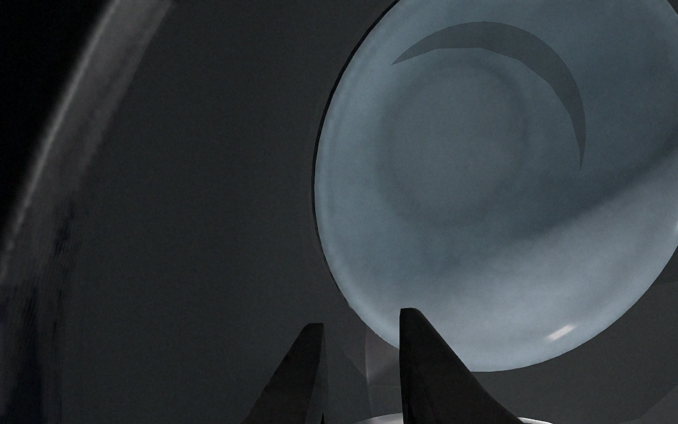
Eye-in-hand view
**Question:** What's the camera's distance to the surface at (87,74)? Reply in plain English.
**Answer:** The photo places the surface at (87,74) at a depth of 105 millimeters.

**Question:** Camera-to-surface at (38,326) range? Reply in plain English.
**Answer:** In this image, the depth of the surface at (38,326) is roughly 154 millimeters.

**Question:** How much distance separates the camera from the surface at (669,91)? Reply in plain English.
**Answer:** Looking through the camera, the surface at (669,91) is about 179 millimeters away.

**Question:** Find out if the surface at (587,73) is farther than 300 millimeters from the camera
Return a boolean.
**Answer:** False

**Question:** Is distance camera to the surface at (532,281) smaller than 90 millimeters? Return a boolean.
**Answer:** False

**Question:** How far away from the viewer does the surface at (667,120) sit? Reply in plain English.
**Answer:** The distance from the camera to the surface at (667,120) is 183 millimeters.

**Question:** Find the distance between the surface at (589,236) and the surface at (532,281). Reply in plain English.
**Answer:** The straight-line distance between the surface at (589,236) and the surface at (532,281) is 22 millimeters.

